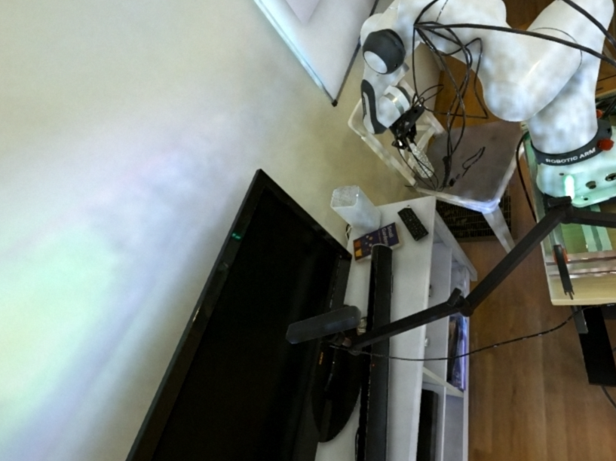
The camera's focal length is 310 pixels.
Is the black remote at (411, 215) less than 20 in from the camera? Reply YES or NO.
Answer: NO
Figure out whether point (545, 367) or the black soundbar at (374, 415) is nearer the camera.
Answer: the black soundbar at (374, 415)
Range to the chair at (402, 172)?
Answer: 56.6 in
